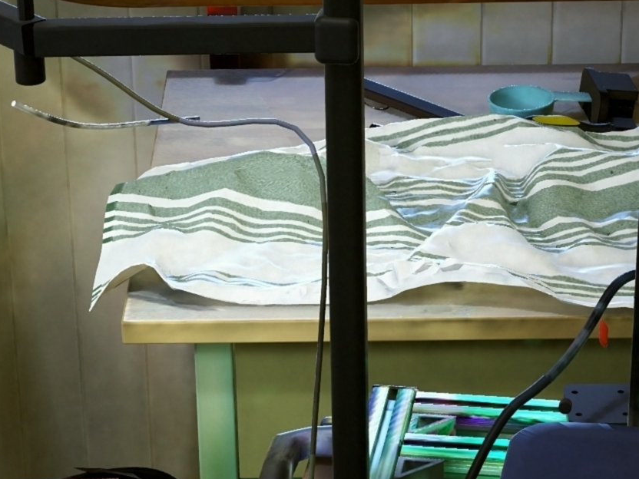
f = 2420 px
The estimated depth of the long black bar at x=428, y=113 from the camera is 2.6 metres.
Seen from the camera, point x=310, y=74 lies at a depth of 2.8 metres.
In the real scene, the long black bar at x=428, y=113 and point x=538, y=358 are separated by 0.4 metres, point to point.
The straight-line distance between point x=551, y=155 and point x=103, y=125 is 0.7 metres.
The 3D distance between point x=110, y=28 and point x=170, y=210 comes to 0.7 metres.
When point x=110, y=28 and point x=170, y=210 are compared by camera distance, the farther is point x=170, y=210.
